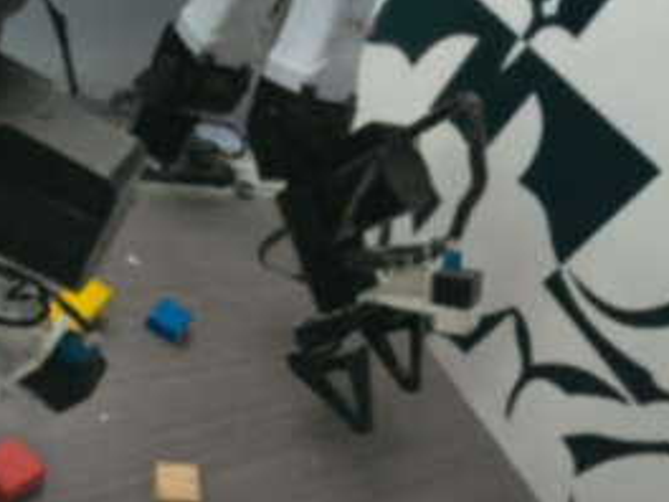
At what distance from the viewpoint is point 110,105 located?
0.75m

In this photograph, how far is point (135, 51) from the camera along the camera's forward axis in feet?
2.90

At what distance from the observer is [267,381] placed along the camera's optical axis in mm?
566

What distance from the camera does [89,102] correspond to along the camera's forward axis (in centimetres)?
73.2

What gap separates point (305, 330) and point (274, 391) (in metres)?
0.08

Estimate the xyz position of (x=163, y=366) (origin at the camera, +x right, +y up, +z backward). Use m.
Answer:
(-0.142, -0.097, -0.516)

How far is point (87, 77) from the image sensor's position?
2.539 ft

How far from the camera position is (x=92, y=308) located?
1.584ft

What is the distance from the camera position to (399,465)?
57.6 cm

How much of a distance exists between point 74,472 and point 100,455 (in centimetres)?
2.3

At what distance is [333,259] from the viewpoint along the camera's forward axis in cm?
52.4

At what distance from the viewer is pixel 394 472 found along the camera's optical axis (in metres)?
0.57

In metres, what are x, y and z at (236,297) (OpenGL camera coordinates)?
(-0.098, -0.049, -0.629)

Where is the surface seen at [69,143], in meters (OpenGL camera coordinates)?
(-0.106, 0.041, -0.257)
